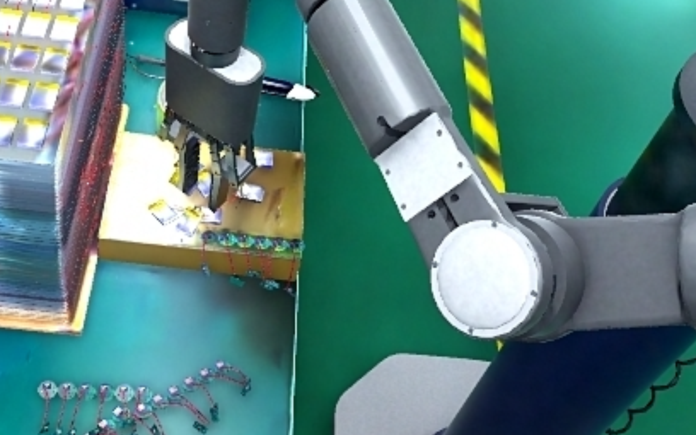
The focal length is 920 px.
Q: Taking depth into account, what's the distance between the wooden board located at (86, 290) and the spot at pixel (589, 388)? Use mm. Number only.
A: 627
Q: Taking depth into account, what's the distance between the tan rectangular block located at (285, 179) and the spot at pixel (348, 241)? Use mm. Number only.
A: 963
Q: Taking depth into account, what's the distance between the spot at pixel (531, 202) and the spot at pixel (144, 142)? Use mm. Number only.
A: 500
Q: Taking depth into account, what's the distance between the spot at pixel (425, 304) and the spot at pixel (591, 147)? Use mm. Number only.
A: 652
Q: Camera distance of the spot at pixel (425, 304)? Use mm. Number only.
A: 1901
Q: Does the spot at pixel (589, 388) or the tan rectangular block located at (285, 179) sit farther from the camera?
A: spot at pixel (589, 388)
Q: What is the depth value of the spot at pixel (524, 331)? Use mm. Number only.
A: 558
